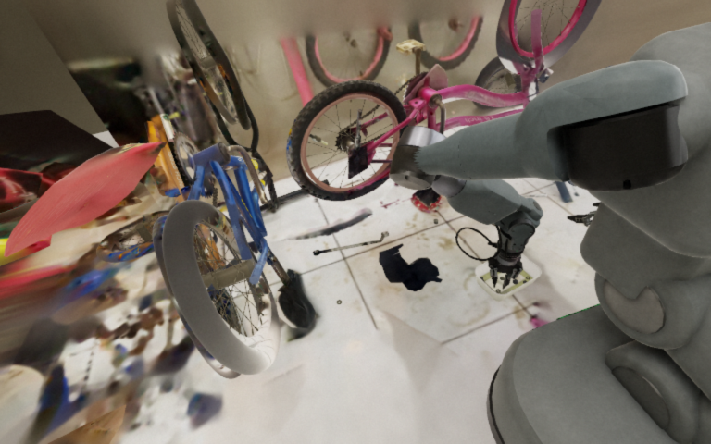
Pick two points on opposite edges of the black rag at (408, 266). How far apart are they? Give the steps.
Actual size ~ 17.1 cm
Opposite edges: (386, 277), (428, 258)
Size in the image = sqrt((428 - 386)**2 + (277 - 258)**2) = 46 px
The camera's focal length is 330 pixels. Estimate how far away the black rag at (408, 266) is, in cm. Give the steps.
Depth = focal length * actual size / size in the image = 330 * 17.1 / 46 = 122.7 cm
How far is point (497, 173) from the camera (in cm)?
46.5
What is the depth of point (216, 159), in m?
0.820
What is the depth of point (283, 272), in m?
1.052
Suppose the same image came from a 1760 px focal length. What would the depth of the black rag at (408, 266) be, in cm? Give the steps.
Depth = focal length * actual size / size in the image = 1760 * 17.1 / 46 = 654.3 cm
